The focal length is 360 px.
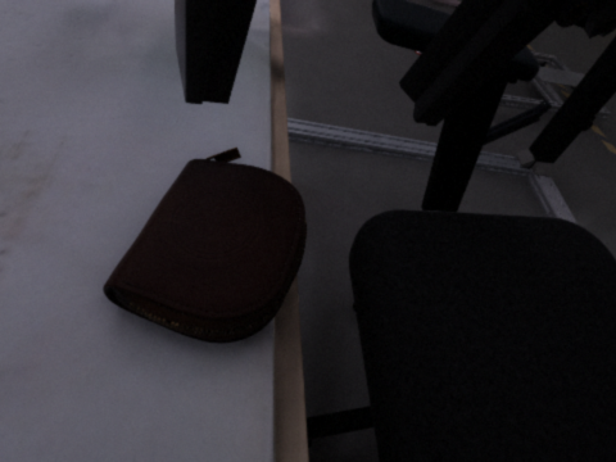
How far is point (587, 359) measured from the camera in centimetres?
43.1

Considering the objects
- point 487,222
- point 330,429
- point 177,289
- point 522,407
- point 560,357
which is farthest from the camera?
point 330,429

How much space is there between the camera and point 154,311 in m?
0.18

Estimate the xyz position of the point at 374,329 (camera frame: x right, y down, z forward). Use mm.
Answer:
(82, 121, 438)

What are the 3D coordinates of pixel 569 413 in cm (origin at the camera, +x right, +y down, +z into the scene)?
(30.1, 21.1, 38.6)

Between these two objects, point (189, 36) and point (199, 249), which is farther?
point (199, 249)

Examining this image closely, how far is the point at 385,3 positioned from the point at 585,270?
1.609 feet

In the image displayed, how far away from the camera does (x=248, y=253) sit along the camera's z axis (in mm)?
199

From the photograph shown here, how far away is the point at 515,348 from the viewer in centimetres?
42.9

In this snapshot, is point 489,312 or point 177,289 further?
point 489,312

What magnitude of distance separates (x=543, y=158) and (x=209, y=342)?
1.54 metres

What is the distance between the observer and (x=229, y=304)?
18.0 cm

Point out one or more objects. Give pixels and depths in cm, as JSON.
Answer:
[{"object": "brown leather wallet", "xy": [234, 252], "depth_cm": 19.8}]

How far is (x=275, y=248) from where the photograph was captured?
0.20 m

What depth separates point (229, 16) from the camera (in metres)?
0.09

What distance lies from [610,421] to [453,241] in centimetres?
28.1

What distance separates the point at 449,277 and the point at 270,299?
36.9cm

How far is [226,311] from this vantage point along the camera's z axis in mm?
178
